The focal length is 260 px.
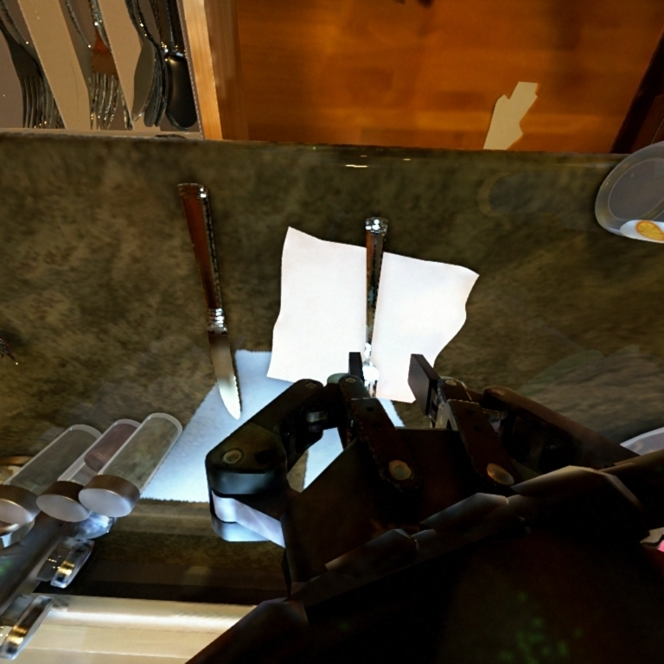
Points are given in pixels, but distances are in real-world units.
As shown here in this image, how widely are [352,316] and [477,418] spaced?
0.511 ft

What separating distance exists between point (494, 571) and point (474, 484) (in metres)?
0.044

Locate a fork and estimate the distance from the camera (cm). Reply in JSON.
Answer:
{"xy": [105, 58], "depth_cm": 26.2}

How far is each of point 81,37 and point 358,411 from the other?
0.443 meters

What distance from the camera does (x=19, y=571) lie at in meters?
0.290

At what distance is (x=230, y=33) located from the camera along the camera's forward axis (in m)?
0.257

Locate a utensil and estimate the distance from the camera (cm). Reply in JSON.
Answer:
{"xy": [161, 16], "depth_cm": 23.8}

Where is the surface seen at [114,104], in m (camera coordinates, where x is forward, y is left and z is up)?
(0.270, 0.223, 0.234)

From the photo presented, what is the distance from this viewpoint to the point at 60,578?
0.322 m

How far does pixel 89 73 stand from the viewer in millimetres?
276

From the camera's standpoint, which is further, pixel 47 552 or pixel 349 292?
pixel 47 552

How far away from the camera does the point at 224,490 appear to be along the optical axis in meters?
0.073

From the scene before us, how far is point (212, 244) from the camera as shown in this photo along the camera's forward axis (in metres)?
0.206

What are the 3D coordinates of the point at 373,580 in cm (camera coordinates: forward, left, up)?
(3.0, -0.5, -2.8)

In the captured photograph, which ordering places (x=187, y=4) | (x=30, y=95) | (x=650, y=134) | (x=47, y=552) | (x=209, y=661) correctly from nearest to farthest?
(x=209, y=661), (x=187, y=4), (x=30, y=95), (x=47, y=552), (x=650, y=134)

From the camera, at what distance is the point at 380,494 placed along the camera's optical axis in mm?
68

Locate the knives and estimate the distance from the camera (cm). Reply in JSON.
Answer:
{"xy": [222, 351], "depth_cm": 25.4}

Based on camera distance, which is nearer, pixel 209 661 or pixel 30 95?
pixel 209 661

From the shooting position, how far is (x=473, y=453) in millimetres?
74

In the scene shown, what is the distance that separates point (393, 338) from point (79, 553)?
0.481m
